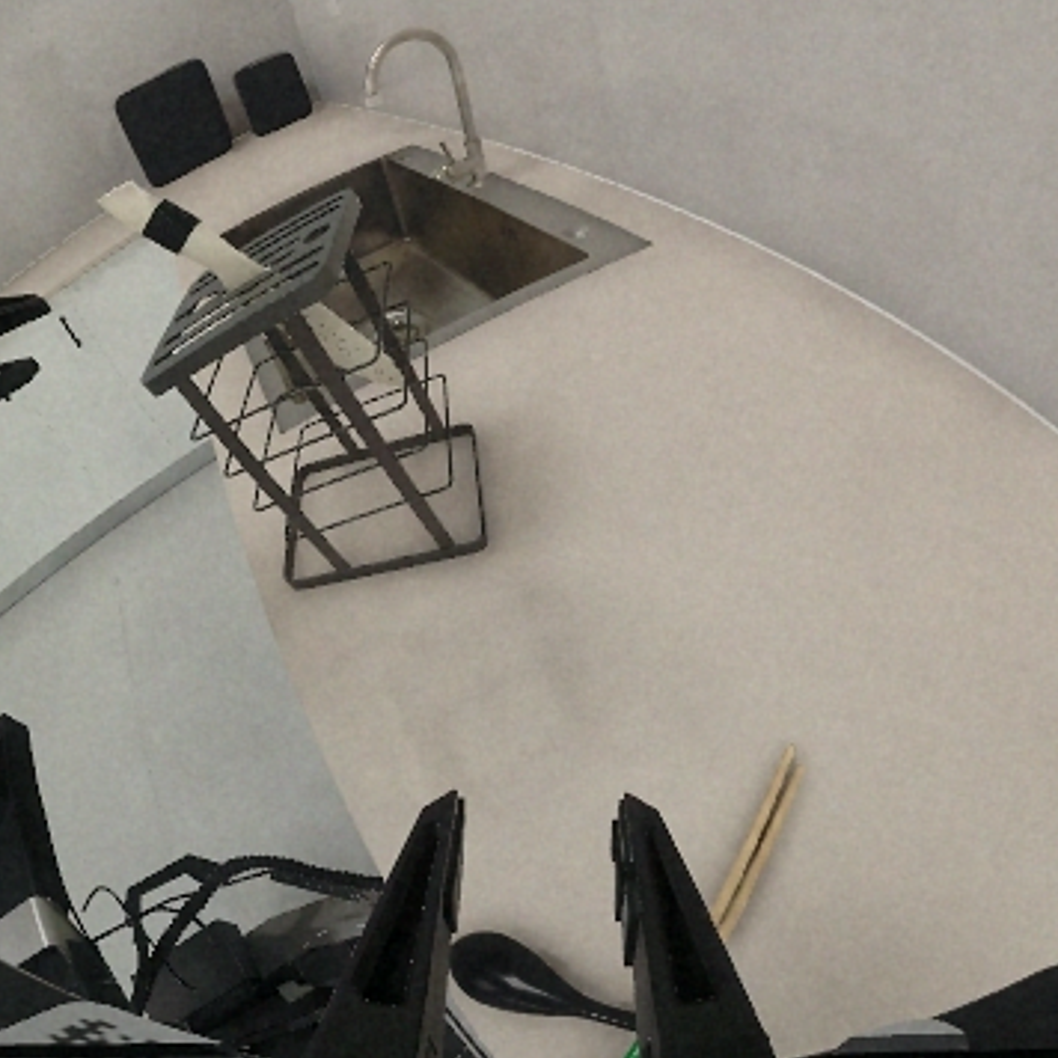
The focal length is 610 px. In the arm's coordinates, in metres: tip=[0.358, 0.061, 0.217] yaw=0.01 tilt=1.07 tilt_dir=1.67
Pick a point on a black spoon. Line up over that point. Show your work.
Black spoon: at (503, 958)
Going straight down, the gripper lands at: (601, 867)
Error right in the image ≈ -0.045 m
Error up in the image ≈ -0.048 m
Image right, in the arm's axes = (cos(yaw), sin(yaw)) = (cos(0.01), sin(0.01)) = (1.000, 0.010)
Image up, in the arm's axes = (-sin(yaw), cos(yaw)) = (-0.010, 1.000)
Move = error right × image right + error up × image up = -0.045 × (1.000, 0.010) + (-0.048) × (-0.010, 1.000) = (-0.045, -0.048) m
New position = tip + move = (0.358, 0.061) + (-0.045, -0.048) = (0.313, 0.013) m
Distance to move = √((-0.045)² + (-0.048)²) = 0.066 m
Lined up already (within 0.02 m)? 0.066 ≥ 0.02, so no
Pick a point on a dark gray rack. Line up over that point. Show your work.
Dark gray rack: at (319, 283)
Going straight down, the gripper lands at: (601, 867)
Error right in the image ≈ -0.095 m
Error up in the image ≈ 0.202 m
Image right, in the arm's axes = (cos(yaw), sin(yaw)) = (cos(0.01), sin(0.01)) = (1.000, 0.010)
Image up, in the arm's axes = (-sin(yaw), cos(yaw)) = (-0.010, 1.000)
Move = error right × image right + error up × image up = -0.095 × (1.000, 0.010) + 0.202 × (-0.010, 1.000) = (-0.097, 0.201) m
New position = tip + move = (0.358, 0.061) + (-0.097, 0.201) = (0.261, 0.262) m
Distance to move = √((-0.097)² + 0.201²) = 0.223 m
Lined up already (within 0.02 m)? 0.223 ≥ 0.02, so no
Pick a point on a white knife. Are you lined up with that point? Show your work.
White knife: at (182, 233)
Going straight down, the gripper lands at: (601, 867)
Error right in the image ≈ -0.171 m
Error up in the image ≈ 0.235 m
Image right, in the arm's axes = (cos(yaw), sin(yaw)) = (cos(0.01), sin(0.01)) = (1.000, 0.010)
Image up, in the arm's axes = (-sin(yaw), cos(yaw)) = (-0.010, 1.000)
Move = error right × image right + error up × image up = -0.171 × (1.000, 0.010) + 0.235 × (-0.010, 1.000) = (-0.173, 0.233) m
New position = tip + move = (0.358, 0.061) + (-0.173, 0.233) = (0.185, 0.294) m
Distance to move = √((-0.173)² + 0.233²) = 0.290 m
Lined up (within 0.02 m)? 0.290 ≥ 0.02, so no
